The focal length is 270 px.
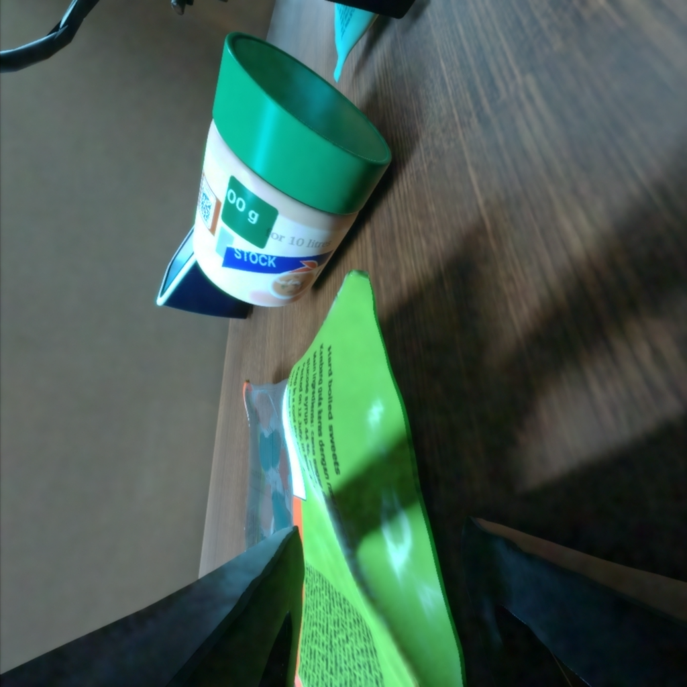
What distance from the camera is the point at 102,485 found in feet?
1.057

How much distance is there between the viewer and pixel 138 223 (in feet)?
1.434

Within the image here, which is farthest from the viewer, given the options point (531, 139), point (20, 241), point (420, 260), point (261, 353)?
point (20, 241)

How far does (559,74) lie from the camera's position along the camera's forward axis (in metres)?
0.060

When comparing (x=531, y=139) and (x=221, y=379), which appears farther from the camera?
(x=221, y=379)

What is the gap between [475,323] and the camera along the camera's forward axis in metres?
0.068

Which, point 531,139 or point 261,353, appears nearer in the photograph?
point 531,139

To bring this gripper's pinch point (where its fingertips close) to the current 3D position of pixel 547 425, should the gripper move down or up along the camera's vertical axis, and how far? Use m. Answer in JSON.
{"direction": "up", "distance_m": 0.031}

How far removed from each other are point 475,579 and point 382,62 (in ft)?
0.660

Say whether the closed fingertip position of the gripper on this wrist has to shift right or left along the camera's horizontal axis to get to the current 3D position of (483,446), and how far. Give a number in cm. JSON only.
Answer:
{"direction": "right", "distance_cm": 2.4}

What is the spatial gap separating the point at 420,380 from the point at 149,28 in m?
0.947

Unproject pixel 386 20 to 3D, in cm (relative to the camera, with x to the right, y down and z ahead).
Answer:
(2.2, -16.4, 13.6)

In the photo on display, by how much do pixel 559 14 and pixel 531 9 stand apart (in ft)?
0.037

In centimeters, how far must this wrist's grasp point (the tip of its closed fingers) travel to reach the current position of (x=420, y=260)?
8.1

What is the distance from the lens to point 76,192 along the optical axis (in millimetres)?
403

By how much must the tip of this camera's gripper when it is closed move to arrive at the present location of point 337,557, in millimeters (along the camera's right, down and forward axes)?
(-9, 14, 17)

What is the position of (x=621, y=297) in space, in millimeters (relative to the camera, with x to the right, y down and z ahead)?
(47, -8, 46)

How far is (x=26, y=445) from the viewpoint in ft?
0.981

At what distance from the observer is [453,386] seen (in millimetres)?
71

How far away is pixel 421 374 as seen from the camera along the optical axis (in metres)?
0.081

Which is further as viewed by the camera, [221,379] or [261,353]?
[221,379]

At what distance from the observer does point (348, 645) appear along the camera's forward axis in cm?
6.9

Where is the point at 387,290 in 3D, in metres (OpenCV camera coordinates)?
(0.016, -0.020, 0.101)

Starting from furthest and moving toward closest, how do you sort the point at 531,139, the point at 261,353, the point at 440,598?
1. the point at 261,353
2. the point at 531,139
3. the point at 440,598

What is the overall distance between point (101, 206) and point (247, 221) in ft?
1.606

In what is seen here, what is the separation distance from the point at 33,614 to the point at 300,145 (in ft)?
1.573

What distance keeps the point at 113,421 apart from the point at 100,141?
458 millimetres
